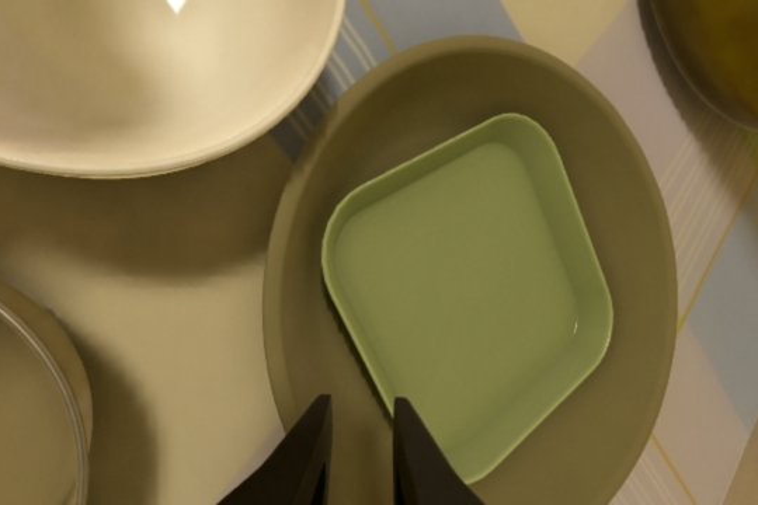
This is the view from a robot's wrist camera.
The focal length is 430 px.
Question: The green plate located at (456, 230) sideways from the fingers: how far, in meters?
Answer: 0.040 meters right to line up with the green plate located at (456, 230).

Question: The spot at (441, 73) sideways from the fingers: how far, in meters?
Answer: 0.028 meters right to line up with the spot at (441, 73).

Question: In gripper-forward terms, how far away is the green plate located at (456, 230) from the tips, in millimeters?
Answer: The green plate located at (456, 230) is 104 millimeters ahead.

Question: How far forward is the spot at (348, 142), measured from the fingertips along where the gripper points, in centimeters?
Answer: About 8.0 centimeters.

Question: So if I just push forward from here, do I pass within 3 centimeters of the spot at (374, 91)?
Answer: No

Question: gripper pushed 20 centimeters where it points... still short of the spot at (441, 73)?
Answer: No

